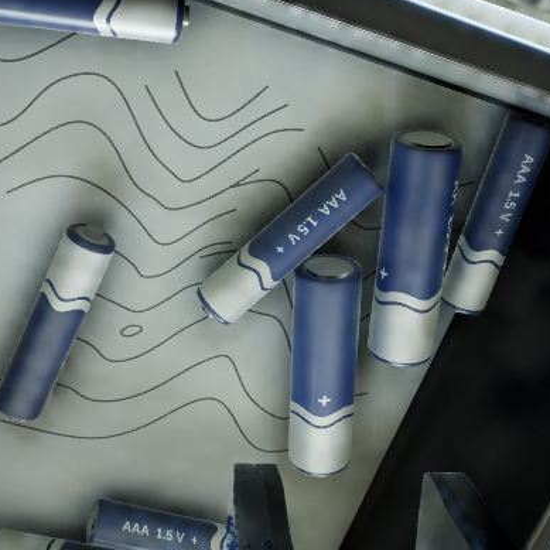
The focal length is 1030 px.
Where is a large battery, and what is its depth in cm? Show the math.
Pixel: (334, 393)
Edge pixels: (321, 476), (328, 254)
Span in the image = √((328 − 321)² + (476 − 254)²) = 222 px
Real span ≈ 5.0 cm
Distance = focal length × real span / span in the image = 1030 × 5.0 / 222 = 23.2 cm
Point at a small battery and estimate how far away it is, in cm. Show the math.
Pixel: (477, 283)
Edge pixels: (456, 312), (534, 116)
Span in the image = √((534 − 456)² + (312 − 116)²) = 211 px
Real span ≈ 4.4 cm
Distance = focal length × real span / span in the image = 1030 × 4.4 / 211 = 21.5 cm
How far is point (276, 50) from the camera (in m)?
0.20
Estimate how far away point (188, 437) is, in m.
0.23
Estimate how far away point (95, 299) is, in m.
0.21
